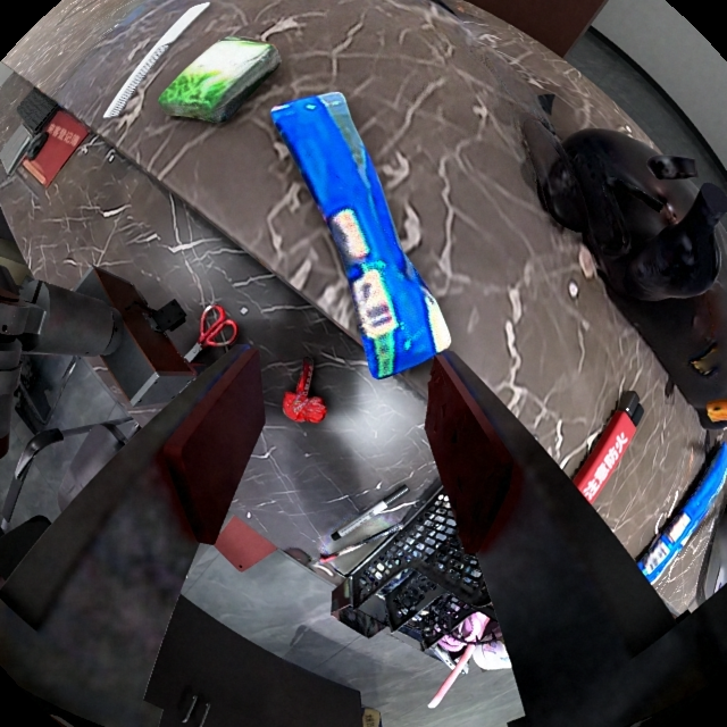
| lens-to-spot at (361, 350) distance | 0.485 m |
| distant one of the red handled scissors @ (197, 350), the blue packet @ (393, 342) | the red handled scissors |
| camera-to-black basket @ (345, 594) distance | 0.427 m |
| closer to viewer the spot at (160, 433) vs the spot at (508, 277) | the spot at (160, 433) |
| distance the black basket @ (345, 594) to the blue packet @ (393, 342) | 0.473 m |
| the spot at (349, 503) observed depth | 0.476 m |
